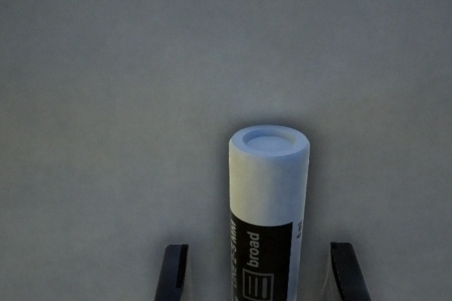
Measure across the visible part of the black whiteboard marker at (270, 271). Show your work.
Real size ≈ 1.7 cm
Edge pixels: (231, 271), (298, 271)
Size in pixels = 298 - 231 = 67 px
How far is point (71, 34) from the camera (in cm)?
10.8
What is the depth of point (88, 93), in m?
0.12
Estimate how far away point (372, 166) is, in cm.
12.5
